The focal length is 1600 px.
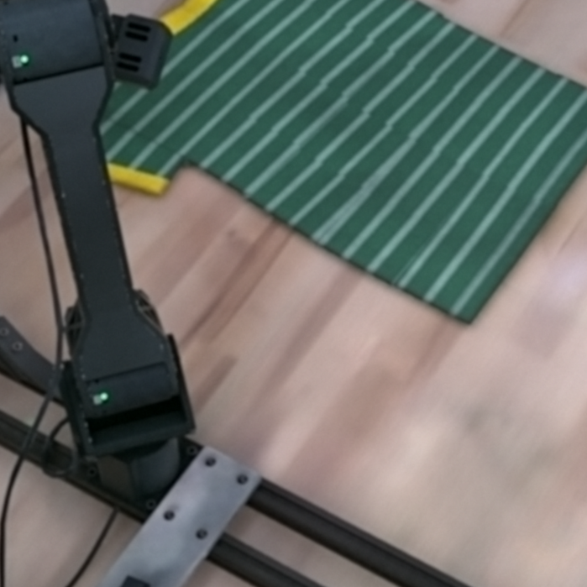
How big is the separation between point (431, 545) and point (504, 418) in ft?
0.428

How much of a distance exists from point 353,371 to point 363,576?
0.186m

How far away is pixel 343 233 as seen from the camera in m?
1.389

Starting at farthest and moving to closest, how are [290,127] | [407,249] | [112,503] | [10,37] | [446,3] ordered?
[446,3]
[290,127]
[407,249]
[112,503]
[10,37]

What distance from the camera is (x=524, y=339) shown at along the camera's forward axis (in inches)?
52.13

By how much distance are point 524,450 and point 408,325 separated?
150 mm

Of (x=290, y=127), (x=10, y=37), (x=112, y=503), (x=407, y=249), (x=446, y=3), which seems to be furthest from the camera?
(x=446, y=3)

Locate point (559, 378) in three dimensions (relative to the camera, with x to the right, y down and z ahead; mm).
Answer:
(218, 69, 1300)

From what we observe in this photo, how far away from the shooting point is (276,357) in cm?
131.6

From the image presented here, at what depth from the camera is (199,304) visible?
135.0 cm

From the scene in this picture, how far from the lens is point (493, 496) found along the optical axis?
123.5cm

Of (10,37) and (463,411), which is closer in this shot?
(10,37)

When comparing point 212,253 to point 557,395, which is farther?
point 212,253

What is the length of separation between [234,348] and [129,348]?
0.679 ft

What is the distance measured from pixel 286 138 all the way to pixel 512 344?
295mm

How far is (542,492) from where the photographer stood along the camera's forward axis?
1.236m

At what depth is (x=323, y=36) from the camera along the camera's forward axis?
1536mm

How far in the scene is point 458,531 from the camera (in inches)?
47.91

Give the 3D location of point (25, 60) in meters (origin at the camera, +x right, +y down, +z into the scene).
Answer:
(-0.166, -0.144, 0.995)

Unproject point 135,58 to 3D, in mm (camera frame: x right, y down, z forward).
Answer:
(-136, -203, 1382)

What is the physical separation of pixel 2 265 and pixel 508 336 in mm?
436

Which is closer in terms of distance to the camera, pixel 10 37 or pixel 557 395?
pixel 10 37

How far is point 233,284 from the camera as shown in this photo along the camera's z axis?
4.471 feet
